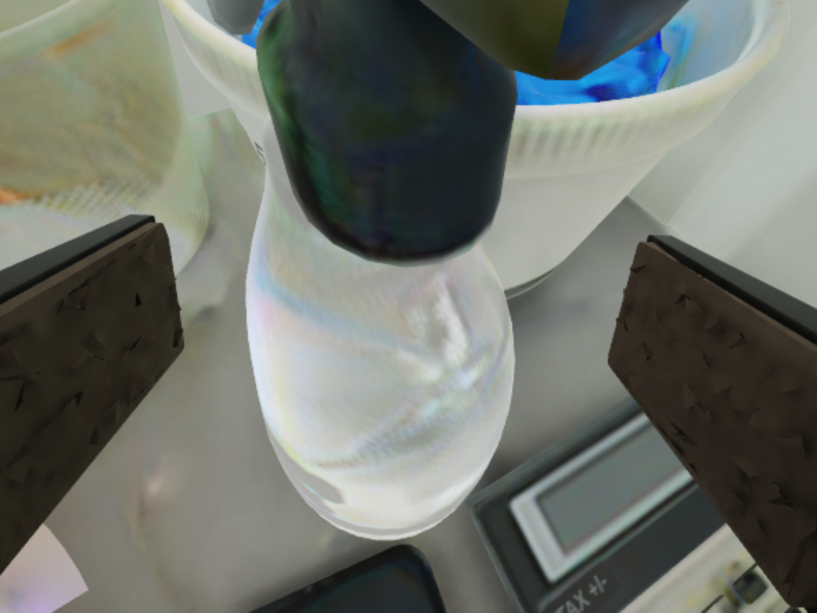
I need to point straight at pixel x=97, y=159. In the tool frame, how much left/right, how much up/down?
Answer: Shift 10.3 cm to the left and 1.1 cm up.
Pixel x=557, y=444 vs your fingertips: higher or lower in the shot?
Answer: In the shot, pixel x=557, y=444 appears lower than the fingertips.
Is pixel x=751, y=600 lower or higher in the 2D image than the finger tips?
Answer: In the 2D image, pixel x=751, y=600 appears lower than the finger tips.
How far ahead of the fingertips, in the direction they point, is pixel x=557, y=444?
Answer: 5.4 cm ahead.
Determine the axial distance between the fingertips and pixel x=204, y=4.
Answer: Still 12.2 cm.
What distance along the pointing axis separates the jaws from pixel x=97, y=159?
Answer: 8.6 cm along the approach axis.
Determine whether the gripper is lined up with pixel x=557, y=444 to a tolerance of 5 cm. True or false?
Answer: false
